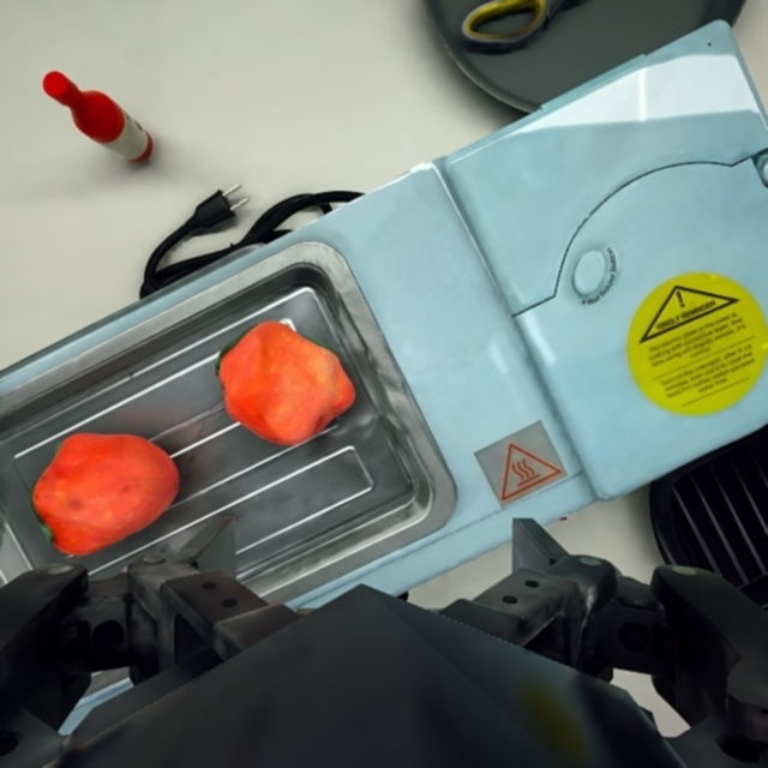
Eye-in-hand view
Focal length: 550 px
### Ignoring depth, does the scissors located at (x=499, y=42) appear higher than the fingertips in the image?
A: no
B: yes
B

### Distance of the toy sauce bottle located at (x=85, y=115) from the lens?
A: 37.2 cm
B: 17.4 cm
A

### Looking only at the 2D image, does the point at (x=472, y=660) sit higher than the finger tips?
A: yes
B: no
B

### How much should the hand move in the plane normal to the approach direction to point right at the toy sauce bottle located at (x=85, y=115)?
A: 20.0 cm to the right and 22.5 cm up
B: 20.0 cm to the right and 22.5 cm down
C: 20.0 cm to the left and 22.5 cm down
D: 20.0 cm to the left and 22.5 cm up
D

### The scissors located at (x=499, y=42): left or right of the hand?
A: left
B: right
B

